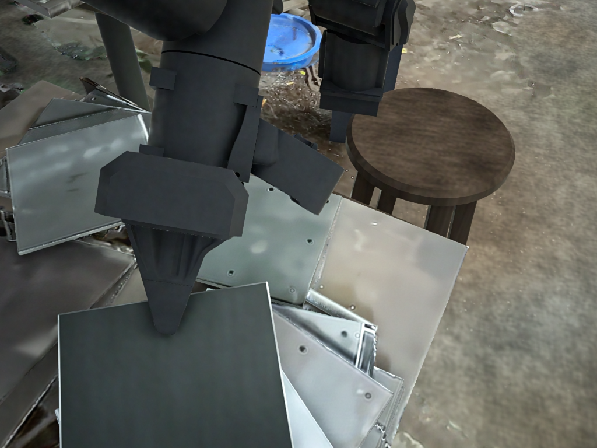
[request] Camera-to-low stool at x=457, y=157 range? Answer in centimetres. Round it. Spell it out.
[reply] seventy-nine centimetres
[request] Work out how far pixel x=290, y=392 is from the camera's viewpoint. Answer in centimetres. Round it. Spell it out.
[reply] thirty-two centimetres
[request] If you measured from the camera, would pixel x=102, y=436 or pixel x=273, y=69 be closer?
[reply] pixel x=102, y=436
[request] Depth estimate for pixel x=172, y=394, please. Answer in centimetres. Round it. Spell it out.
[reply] twenty-nine centimetres
